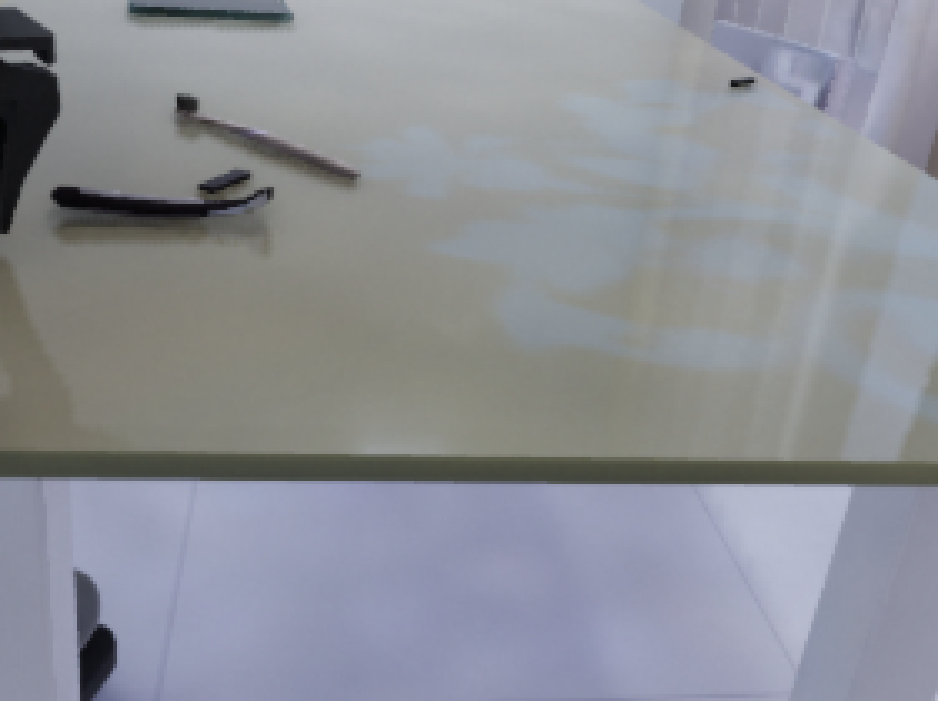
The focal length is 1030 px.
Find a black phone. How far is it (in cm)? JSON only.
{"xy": [268, 11], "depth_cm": 109.3}
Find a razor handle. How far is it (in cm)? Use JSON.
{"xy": [165, 205], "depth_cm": 55.2}
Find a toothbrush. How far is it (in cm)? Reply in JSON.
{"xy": [315, 158], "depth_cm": 66.4}
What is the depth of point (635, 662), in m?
1.321
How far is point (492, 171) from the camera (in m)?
0.702
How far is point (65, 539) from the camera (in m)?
0.548
